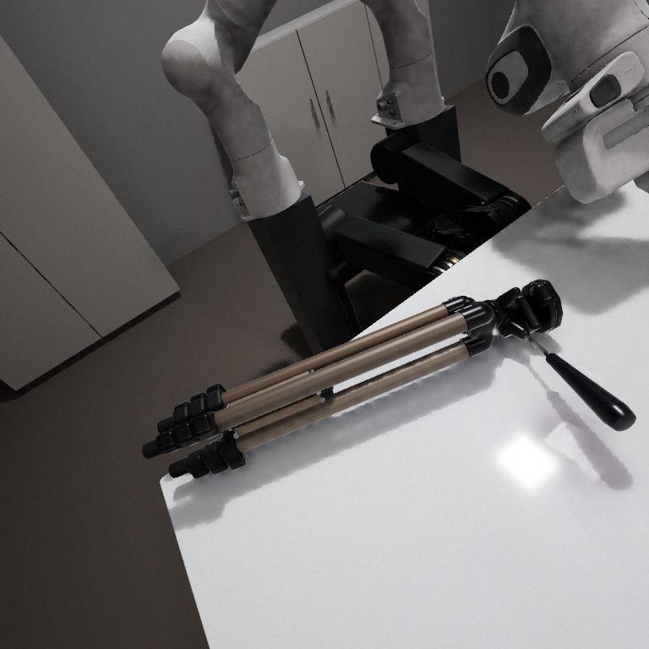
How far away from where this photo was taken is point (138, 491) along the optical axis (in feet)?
4.378

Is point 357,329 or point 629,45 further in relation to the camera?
point 357,329

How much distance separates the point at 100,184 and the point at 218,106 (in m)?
1.217

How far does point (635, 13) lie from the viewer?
1.265ft

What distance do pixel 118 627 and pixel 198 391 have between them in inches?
29.64

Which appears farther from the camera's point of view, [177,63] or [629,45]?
[177,63]

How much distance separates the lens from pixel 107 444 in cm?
154.3

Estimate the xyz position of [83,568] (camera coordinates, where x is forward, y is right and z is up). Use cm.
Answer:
(119.6, -70.9, -71.6)

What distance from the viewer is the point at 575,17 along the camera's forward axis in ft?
1.314

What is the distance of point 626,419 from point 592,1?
390 mm

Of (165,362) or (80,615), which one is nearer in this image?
(80,615)

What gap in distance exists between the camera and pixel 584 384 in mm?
343

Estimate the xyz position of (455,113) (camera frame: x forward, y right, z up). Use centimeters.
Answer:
(112.9, 36.2, 58.5)

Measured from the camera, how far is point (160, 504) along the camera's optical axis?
4.162 feet

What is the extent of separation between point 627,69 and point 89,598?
1554 millimetres

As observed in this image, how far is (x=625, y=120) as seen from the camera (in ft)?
1.342

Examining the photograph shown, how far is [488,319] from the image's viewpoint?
40.7 cm

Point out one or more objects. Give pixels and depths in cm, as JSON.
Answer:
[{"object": "tripod", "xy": [294, 390], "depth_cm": 40.4}]
